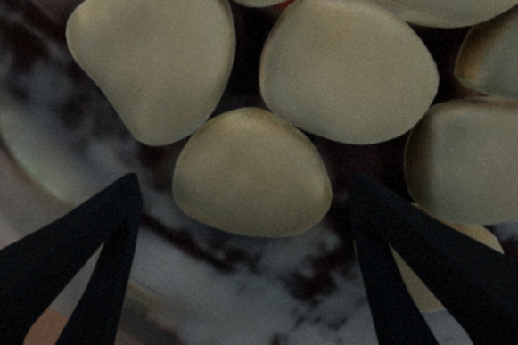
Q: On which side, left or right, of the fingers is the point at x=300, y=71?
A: The answer is right.
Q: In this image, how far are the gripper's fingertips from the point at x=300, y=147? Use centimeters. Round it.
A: Something like 2 cm.
